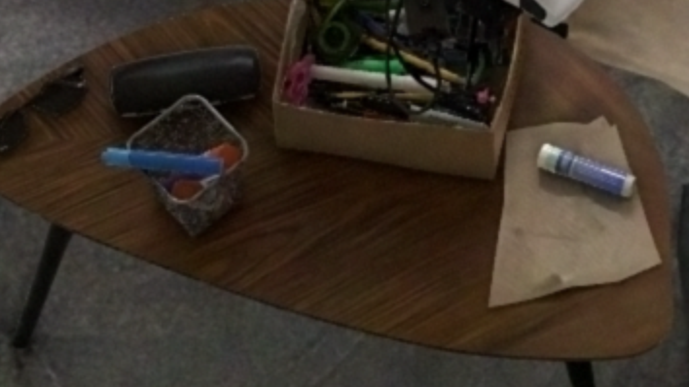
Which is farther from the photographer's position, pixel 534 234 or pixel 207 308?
pixel 207 308

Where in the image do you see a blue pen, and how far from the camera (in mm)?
(180, 162), 4143 mm

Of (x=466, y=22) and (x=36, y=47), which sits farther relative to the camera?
(x=36, y=47)

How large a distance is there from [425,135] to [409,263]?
0.442 ft

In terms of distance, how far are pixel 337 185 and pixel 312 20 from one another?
19.3 cm

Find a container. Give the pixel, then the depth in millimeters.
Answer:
(183, 214), 4182 millimeters

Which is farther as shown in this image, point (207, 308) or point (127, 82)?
point (207, 308)

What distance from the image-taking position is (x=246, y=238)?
4239 mm

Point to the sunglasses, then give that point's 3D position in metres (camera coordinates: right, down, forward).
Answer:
[8,133], at (-0.349, -0.063, 4.305)

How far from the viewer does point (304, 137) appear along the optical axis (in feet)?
13.947

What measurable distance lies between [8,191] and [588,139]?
601mm

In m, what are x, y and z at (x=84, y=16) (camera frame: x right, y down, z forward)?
(-0.308, -0.210, 4.910)

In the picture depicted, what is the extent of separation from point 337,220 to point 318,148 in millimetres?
82

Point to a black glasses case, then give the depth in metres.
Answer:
[178,76], 4.285 metres

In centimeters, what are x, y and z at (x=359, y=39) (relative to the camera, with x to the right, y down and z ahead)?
(1.5, -15.9, 426.7)

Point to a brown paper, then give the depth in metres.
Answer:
[534,253], 4.212 metres

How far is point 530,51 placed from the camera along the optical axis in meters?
4.317

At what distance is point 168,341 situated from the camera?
4699 mm

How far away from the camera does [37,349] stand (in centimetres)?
473.4

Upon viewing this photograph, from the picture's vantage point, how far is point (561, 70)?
4.305 meters

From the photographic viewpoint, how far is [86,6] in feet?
16.142

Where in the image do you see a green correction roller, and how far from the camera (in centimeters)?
(329, 39), 426.9 centimeters

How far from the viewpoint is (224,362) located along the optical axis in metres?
4.679
